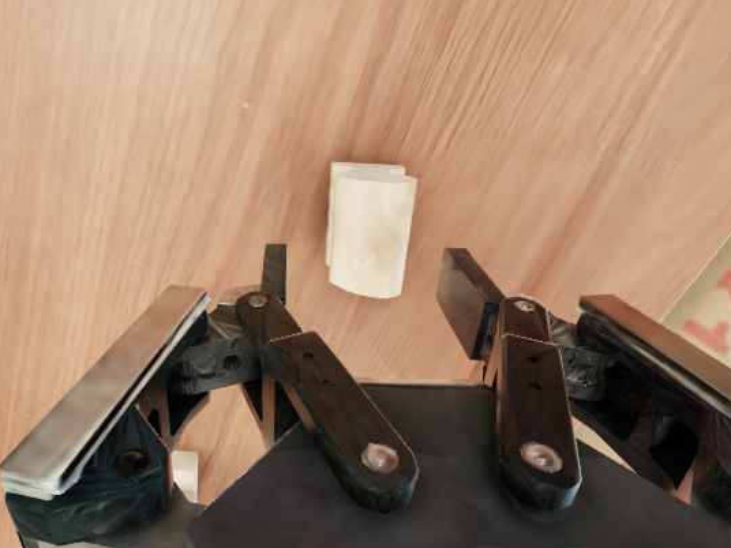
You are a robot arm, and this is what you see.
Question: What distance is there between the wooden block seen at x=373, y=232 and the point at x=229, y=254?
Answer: 7.2 centimetres

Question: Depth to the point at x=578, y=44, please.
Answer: 19.5 centimetres

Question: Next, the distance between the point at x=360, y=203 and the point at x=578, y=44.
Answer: 10.7 centimetres

